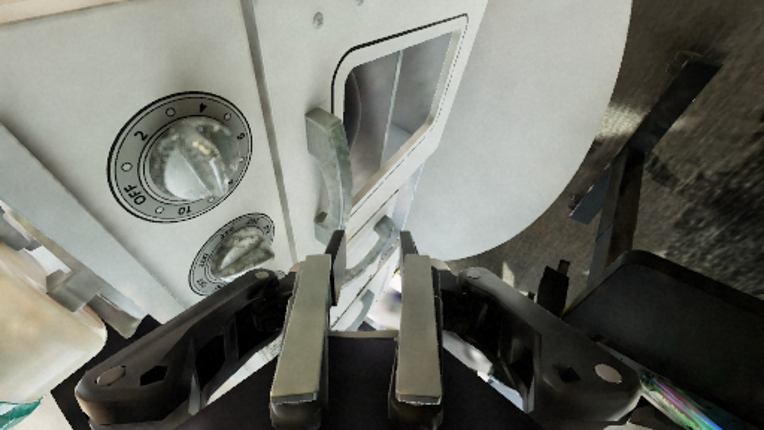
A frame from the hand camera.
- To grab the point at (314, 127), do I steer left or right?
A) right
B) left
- B
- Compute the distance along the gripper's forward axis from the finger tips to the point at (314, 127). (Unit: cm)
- 2.5 centimetres.
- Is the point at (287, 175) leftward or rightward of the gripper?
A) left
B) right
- A
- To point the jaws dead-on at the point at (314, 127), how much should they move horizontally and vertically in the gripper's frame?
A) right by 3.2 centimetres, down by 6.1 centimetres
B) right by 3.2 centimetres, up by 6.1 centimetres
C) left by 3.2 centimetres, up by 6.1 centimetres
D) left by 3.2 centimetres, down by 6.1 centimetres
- C
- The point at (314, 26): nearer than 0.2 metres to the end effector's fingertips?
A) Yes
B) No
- A
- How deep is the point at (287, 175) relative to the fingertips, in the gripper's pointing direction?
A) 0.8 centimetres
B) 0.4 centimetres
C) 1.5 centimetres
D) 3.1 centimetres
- D
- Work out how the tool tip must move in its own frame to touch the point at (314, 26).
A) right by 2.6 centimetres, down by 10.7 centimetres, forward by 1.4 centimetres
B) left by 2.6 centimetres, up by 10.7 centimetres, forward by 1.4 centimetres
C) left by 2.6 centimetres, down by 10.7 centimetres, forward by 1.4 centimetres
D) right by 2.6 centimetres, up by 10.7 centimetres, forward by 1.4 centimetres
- B
